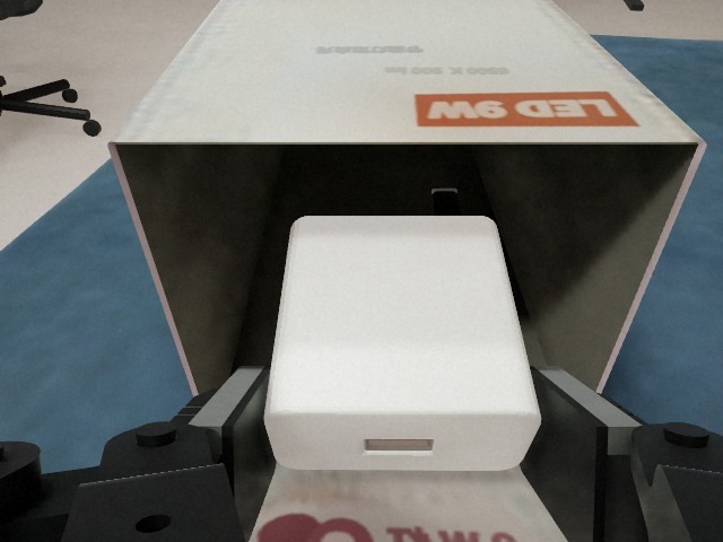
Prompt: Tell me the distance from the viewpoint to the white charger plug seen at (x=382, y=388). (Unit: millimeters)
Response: I'd estimate 98 mm.

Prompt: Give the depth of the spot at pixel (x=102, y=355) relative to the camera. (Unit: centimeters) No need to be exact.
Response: 18 cm from the camera.

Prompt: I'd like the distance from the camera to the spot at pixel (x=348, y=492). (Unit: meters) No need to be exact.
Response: Close to 0.13 m.

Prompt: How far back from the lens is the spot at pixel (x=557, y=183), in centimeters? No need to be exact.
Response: 16 cm or so.

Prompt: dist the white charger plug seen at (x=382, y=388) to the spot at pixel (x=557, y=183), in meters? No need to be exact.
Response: Approximately 0.10 m.

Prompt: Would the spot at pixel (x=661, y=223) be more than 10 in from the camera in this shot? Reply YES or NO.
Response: NO

